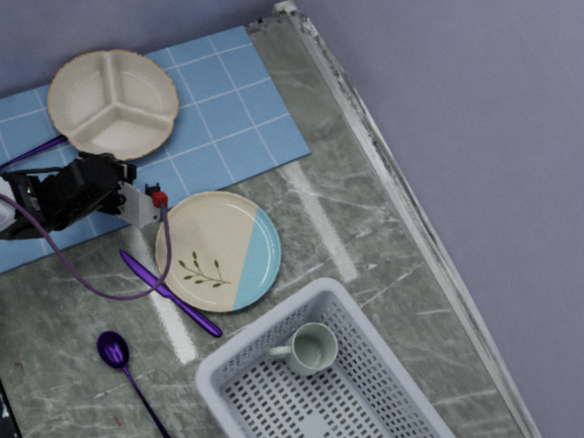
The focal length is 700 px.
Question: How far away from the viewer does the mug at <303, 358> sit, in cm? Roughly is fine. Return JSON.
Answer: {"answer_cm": 112}

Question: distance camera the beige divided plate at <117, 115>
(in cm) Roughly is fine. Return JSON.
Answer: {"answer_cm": 120}

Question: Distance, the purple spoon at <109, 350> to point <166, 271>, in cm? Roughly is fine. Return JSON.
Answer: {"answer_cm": 18}

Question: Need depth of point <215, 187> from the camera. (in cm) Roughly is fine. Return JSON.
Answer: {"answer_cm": 120}

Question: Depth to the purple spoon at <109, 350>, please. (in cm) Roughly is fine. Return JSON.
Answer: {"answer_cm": 107}

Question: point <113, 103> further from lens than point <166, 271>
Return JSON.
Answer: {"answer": true}

